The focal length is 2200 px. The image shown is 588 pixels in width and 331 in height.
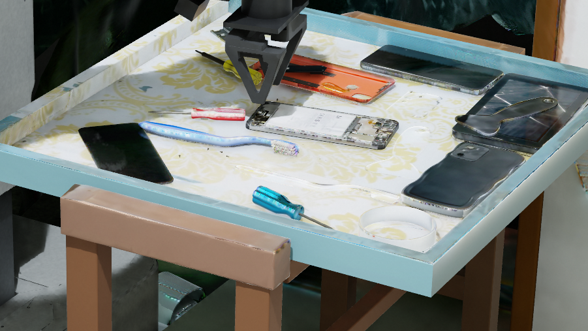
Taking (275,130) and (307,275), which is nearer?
(275,130)

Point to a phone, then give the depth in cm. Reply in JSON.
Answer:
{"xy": [322, 122], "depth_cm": 251.5}

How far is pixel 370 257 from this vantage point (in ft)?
7.234

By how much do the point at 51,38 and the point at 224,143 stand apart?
0.914 meters

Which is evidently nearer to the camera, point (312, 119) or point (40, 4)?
point (312, 119)

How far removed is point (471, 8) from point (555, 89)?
21.8 cm

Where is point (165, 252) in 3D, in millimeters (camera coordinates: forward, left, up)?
(2268, 132, -89)

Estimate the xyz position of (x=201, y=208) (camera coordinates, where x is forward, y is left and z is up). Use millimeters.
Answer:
(2283, 96, -45)

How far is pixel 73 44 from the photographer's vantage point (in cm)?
329.1

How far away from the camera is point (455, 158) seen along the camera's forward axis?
95.59 inches

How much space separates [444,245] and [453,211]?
111 millimetres

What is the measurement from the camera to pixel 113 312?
2.935 m

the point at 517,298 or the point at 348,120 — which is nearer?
the point at 348,120

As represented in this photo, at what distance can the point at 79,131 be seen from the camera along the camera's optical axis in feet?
8.151

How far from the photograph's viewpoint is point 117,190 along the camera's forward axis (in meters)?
2.327

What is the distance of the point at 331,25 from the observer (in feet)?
9.112

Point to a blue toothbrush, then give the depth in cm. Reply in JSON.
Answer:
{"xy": [185, 135], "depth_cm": 246.9}

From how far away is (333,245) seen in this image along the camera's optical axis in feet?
7.286

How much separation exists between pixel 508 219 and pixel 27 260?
3.001 ft
